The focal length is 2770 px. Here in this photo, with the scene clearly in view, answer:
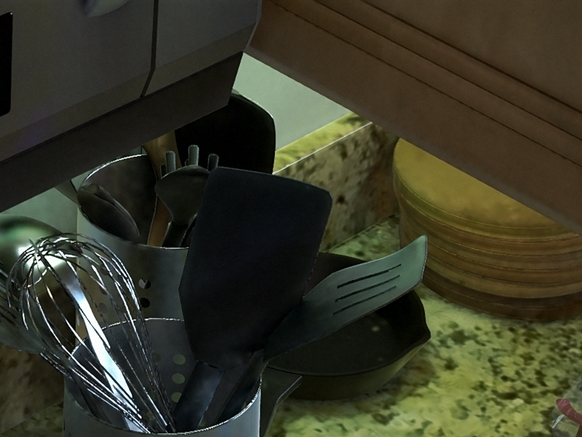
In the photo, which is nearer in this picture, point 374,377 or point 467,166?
point 467,166

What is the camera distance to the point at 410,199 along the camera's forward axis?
80.91 inches

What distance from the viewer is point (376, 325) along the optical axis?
203.6cm

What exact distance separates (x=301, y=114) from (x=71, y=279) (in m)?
0.413

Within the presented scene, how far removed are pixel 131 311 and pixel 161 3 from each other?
0.617m

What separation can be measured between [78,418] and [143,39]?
0.470 metres

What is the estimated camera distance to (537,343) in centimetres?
203.6

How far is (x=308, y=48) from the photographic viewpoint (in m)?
1.302

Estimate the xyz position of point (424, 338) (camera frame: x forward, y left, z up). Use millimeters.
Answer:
(1972, -95, -85)

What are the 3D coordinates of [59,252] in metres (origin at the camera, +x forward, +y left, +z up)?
(1.677, 0.140, -0.021)

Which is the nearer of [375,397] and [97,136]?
[97,136]

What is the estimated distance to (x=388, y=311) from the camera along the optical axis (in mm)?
2038

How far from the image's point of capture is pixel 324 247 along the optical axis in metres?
2.116

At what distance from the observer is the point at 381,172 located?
2.134 meters

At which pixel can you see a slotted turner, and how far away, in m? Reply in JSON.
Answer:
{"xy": [301, 324], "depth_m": 1.659}

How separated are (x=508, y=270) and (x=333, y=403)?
6.92 inches

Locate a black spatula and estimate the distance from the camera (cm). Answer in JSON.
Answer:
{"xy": [251, 242], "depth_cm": 166.0}

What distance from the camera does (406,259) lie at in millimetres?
1673

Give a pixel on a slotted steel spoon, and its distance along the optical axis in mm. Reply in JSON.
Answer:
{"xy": [3, 334], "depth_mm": 1605}

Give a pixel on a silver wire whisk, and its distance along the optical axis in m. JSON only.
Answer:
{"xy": [137, 422], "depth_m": 1.688}

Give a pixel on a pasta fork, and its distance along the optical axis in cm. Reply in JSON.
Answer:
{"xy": [183, 194], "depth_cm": 172.9}

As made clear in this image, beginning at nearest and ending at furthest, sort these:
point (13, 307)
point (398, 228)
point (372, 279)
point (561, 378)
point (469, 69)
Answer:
point (469, 69)
point (372, 279)
point (13, 307)
point (561, 378)
point (398, 228)
